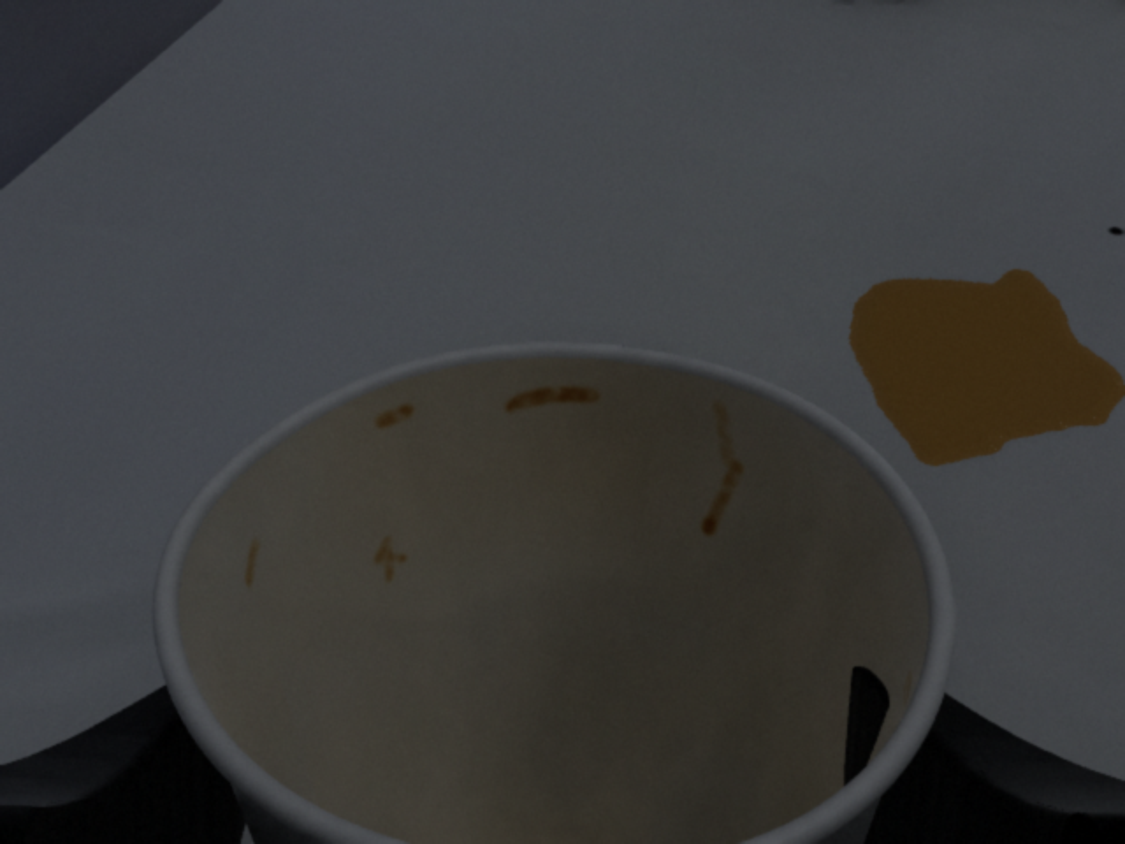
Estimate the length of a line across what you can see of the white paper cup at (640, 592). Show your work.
True span ≈ 8.4 cm
Edge pixels: (153, 592), (952, 592)
Apparent span = 952 - 153 = 799 px
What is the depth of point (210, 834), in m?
0.158
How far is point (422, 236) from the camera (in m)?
0.403
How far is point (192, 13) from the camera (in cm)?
54.3
